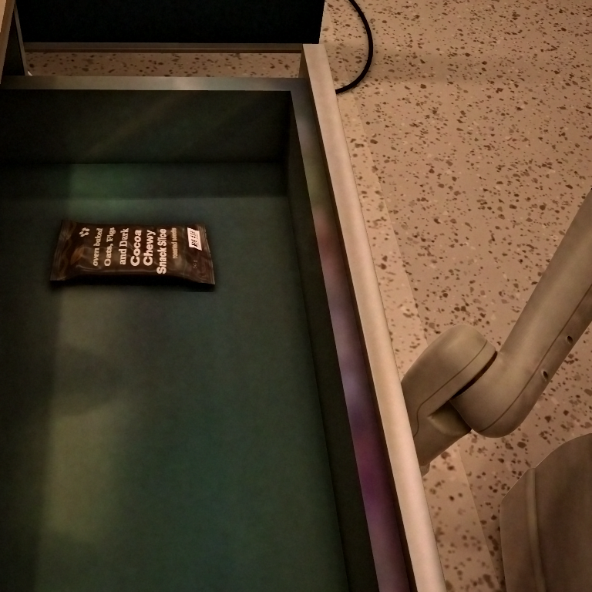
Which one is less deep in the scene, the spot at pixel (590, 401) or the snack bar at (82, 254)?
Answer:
the snack bar at (82, 254)
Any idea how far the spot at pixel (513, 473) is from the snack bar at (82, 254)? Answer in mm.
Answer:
894 millimeters
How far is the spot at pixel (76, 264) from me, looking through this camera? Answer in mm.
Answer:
695 millimeters
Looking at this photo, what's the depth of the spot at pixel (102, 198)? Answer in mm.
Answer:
761 millimeters
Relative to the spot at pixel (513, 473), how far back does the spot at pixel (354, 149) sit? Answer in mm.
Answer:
435 millimeters
